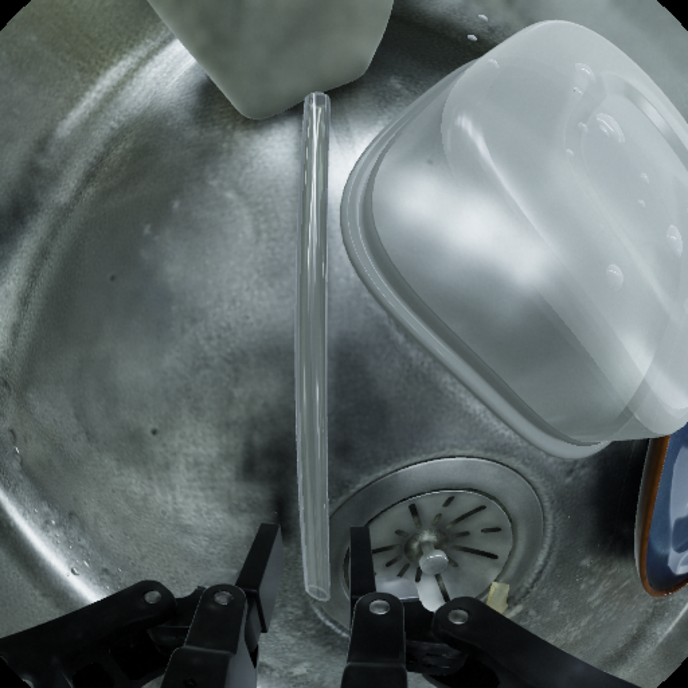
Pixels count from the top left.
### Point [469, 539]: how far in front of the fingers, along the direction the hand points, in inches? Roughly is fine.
The approach-axis offset between the TCP and point [469, 539] is 1 in.

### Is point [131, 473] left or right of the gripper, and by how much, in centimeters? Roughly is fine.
The sideways correction needed to align the end effector with point [131, 473] is 8 cm left.

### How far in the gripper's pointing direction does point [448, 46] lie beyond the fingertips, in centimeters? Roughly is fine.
The fingertips would come level with point [448, 46] after a forward move of 1 cm.

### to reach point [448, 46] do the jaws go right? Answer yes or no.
Yes

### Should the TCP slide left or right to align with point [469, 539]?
Relative to my fingers, point [469, 539] is on my right.

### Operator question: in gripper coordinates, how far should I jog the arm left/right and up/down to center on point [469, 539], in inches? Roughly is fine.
The sideways and vertical offset from the gripper's axis to point [469, 539] is 3 in right and 1 in down.

